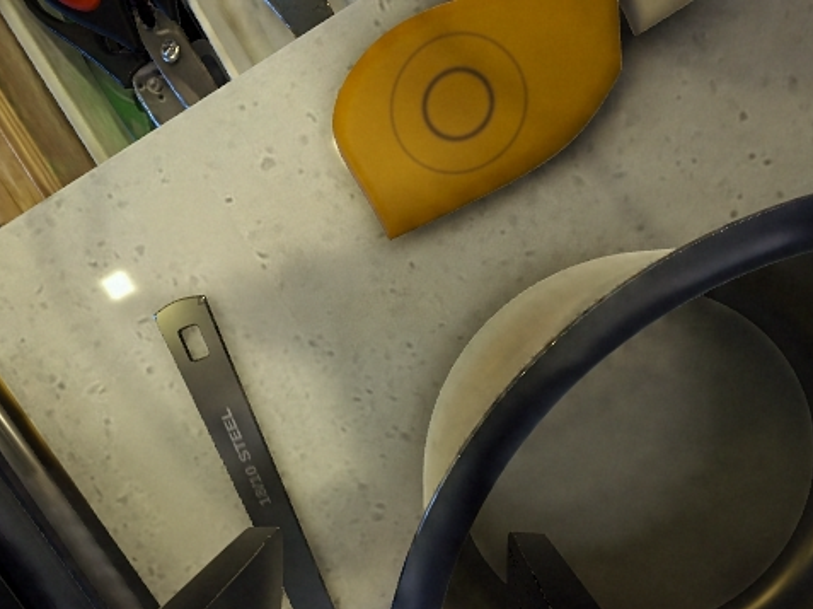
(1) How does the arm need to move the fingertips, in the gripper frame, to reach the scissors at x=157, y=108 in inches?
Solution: left: 5.9 inches, up: 7.6 inches, forward: 6.9 inches
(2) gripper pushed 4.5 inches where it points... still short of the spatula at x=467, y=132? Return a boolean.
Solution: false
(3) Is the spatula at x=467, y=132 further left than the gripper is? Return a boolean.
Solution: false
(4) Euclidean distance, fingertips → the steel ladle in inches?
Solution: 4.5 inches
